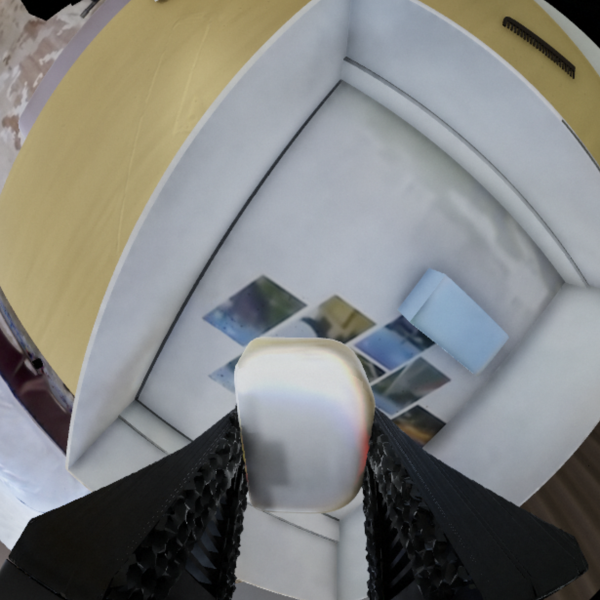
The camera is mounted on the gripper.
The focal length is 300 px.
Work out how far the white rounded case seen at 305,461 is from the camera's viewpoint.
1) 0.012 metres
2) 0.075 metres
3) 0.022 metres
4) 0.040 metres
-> 2) 0.075 metres
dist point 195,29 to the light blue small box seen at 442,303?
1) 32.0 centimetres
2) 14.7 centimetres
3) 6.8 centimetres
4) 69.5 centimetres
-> 1) 32.0 centimetres
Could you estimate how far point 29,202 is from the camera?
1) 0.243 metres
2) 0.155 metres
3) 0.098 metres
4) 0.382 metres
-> 1) 0.243 metres
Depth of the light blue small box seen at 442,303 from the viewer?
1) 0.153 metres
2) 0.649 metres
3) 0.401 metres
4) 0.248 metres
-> 1) 0.153 metres
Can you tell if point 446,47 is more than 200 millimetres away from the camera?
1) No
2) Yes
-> 1) No
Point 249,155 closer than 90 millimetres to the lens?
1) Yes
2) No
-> 2) No
